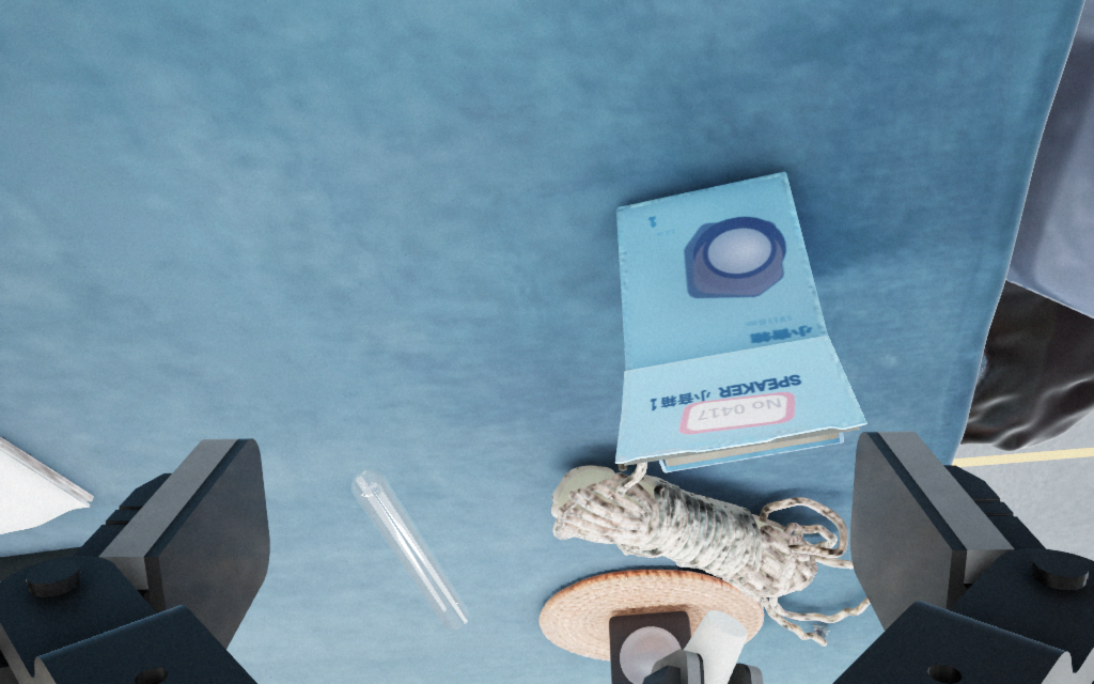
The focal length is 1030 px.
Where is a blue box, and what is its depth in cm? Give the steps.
Pixel: (724, 250)
Edge pixels: (687, 192), (744, 459)
Size in pixels = √((744 − 687)² + (459 − 192)²) = 273 px
True size ≈ 10.7 cm
Distance from the camera = focal length × true size / size in pixels = 1030 × 10.7 / 273 = 40.4 cm
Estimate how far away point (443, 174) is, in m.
0.40
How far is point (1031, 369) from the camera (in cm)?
84.7
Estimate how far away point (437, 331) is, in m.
0.48
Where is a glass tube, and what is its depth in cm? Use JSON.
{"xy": [437, 594], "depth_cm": 67.0}
